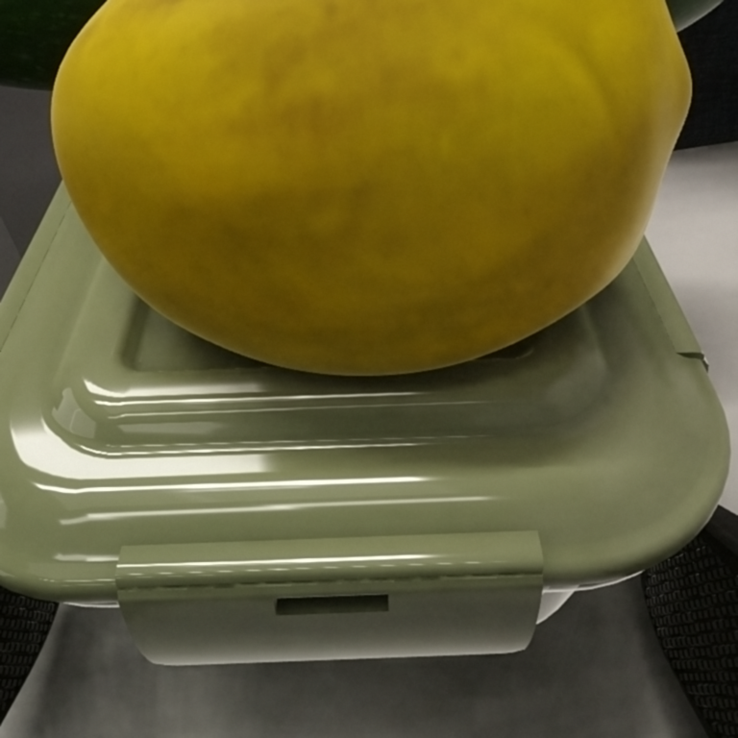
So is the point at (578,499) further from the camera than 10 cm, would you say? No.
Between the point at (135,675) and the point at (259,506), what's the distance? 6.4 cm.
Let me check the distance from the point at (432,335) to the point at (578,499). 2.5 cm.
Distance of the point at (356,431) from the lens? 8.1 cm.
